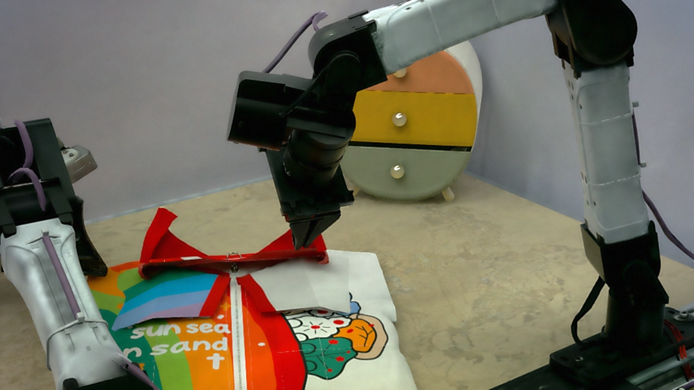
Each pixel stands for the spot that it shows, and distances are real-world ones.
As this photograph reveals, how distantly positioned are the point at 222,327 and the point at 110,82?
52.3 cm

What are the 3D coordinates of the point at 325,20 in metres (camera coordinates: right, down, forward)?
(-0.036, -0.293, 1.806)

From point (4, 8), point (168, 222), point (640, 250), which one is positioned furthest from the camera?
point (4, 8)

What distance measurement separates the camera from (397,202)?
1.67m

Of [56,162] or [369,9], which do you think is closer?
[56,162]

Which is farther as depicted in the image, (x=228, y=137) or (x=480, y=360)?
(x=480, y=360)

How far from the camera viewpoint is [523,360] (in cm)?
121.5

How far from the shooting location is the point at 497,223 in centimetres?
158.3

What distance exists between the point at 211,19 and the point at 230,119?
0.65 meters

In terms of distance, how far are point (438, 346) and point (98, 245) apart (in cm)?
54.7

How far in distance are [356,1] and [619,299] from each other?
844 millimetres

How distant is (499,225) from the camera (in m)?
1.58

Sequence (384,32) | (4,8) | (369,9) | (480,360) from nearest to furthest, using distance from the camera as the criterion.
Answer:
(384,32), (480,360), (4,8), (369,9)

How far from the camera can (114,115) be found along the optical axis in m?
1.63

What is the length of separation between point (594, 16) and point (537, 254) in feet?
1.73

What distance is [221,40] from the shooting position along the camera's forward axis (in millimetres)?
1698

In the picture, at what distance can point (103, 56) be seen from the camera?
5.210 feet

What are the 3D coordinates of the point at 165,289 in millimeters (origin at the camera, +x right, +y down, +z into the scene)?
(-223, 116, 1318)

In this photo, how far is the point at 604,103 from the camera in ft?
3.52

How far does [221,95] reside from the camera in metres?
1.73

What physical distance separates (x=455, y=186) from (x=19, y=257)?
907mm

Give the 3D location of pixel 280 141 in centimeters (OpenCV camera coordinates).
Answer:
(-6.5, -5.2, 104.5)
